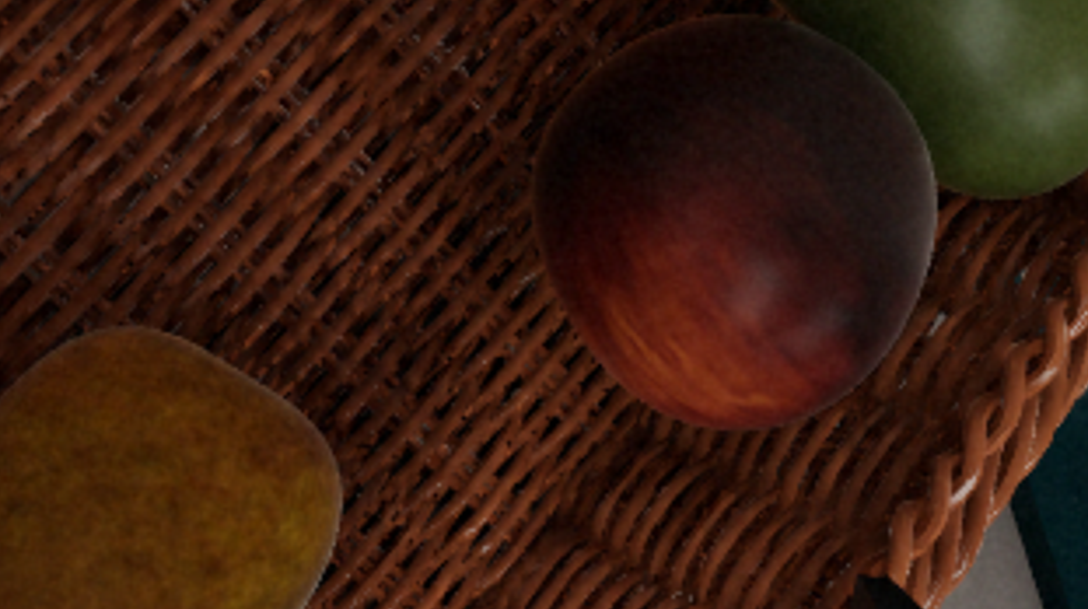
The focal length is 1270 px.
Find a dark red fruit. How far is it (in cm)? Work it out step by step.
Position in the image: (687, 281)
Endpoints: (591, 70), (881, 360)
Apparent span = √((881 − 591)² + (360 − 70)²) = 410 px
Actual span ≈ 6.0 cm
Distance from the camera = focal length × actual span ÷ apparent span = 1270 × 6.0 ÷ 410 = 18.6 cm
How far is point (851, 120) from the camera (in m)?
0.182
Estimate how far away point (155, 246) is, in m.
0.201
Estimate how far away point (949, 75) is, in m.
0.197
